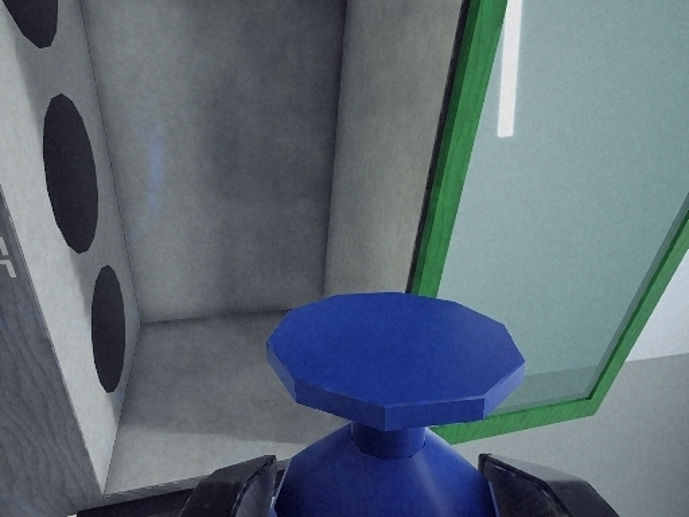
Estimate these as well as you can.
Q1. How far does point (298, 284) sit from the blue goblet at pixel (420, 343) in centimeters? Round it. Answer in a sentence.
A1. The distance is about 27 cm.

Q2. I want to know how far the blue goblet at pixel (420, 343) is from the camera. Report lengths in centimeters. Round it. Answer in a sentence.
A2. It's roughly 7 cm from the lens.

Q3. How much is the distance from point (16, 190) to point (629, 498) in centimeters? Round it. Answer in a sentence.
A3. They're about 181 cm apart.

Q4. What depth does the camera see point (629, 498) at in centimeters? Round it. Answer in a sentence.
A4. Its depth is about 136 cm.

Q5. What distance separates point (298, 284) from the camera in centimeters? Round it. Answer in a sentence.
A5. It's roughly 33 cm from the lens.

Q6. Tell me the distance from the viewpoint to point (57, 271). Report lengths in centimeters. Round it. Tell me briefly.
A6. 16 cm from the camera.

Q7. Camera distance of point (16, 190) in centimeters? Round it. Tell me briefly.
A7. 13 cm.

